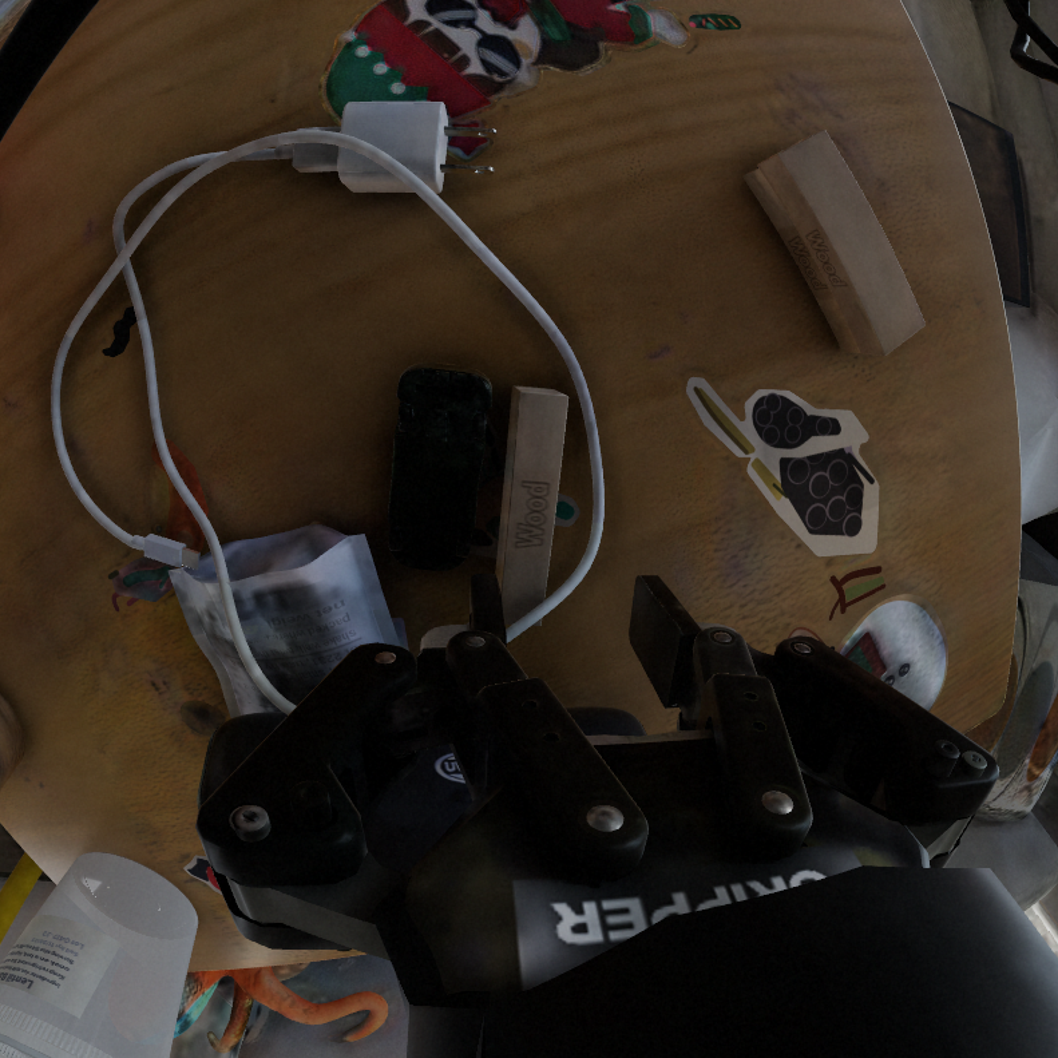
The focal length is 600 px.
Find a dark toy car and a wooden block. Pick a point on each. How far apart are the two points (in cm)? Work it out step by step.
Dark toy car: pixel (456, 431), depth ≈ 17.3 cm
Wooden block: pixel (533, 515), depth ≈ 18.0 cm
Difference in the image plane ≈ 3.4 cm
Depth difference = 18.0 − 17.3 = 0.7 cm
Distance = √(difference in the image plane² + depth difference²) = √(3.4² + 0.7²) = 3.5 cm
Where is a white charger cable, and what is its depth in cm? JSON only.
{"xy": [154, 550], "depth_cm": 18.8}
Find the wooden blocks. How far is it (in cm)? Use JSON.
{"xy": [871, 260], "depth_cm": 14.3}
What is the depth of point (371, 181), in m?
0.144
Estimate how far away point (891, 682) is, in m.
0.241
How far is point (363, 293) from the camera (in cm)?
17.6
